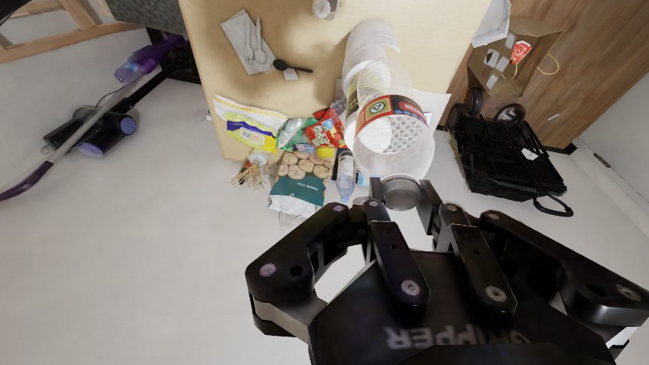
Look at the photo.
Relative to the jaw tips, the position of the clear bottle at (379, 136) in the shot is higher.
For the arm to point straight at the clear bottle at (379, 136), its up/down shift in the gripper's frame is 36mm up.
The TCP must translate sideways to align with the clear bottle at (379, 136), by 14mm to the left.
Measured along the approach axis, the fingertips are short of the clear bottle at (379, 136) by 16mm.
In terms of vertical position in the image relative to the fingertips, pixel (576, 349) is further down.
